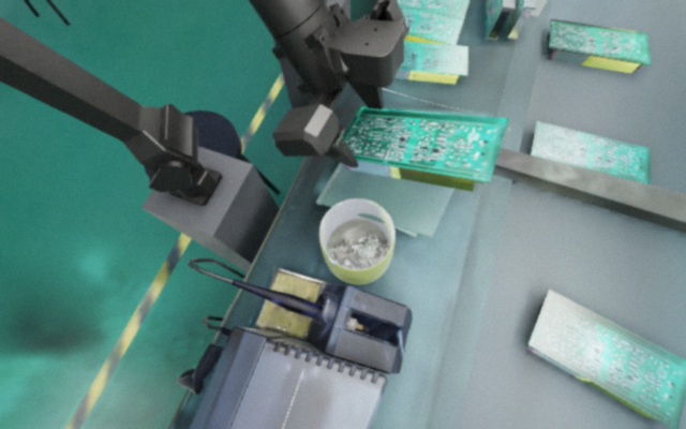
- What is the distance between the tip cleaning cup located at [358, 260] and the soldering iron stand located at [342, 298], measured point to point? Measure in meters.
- Around 0.089 metres.
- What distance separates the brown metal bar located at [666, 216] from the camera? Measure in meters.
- Roughly 0.450 metres.
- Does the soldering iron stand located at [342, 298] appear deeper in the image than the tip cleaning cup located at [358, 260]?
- no
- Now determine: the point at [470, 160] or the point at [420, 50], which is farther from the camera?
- It would be the point at [420, 50].
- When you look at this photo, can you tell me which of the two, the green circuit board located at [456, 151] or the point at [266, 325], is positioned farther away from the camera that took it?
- the point at [266, 325]
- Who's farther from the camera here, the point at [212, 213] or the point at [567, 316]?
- That would be the point at [212, 213].
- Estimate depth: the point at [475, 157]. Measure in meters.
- Maybe 0.313 metres.
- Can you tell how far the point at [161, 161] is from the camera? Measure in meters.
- It's roughly 0.397 metres from the lens.
